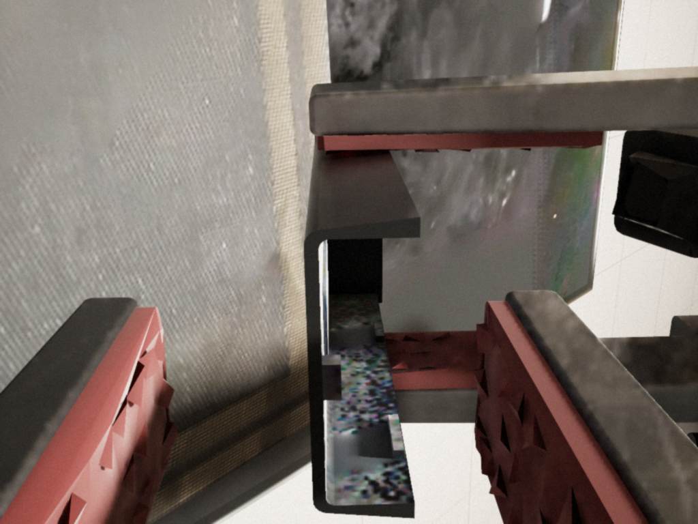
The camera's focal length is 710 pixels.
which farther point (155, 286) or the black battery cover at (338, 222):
point (155, 286)
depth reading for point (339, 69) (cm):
38
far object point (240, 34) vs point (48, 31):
point (240, 34)
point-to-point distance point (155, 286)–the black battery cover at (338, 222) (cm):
27
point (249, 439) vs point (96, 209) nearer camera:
point (96, 209)
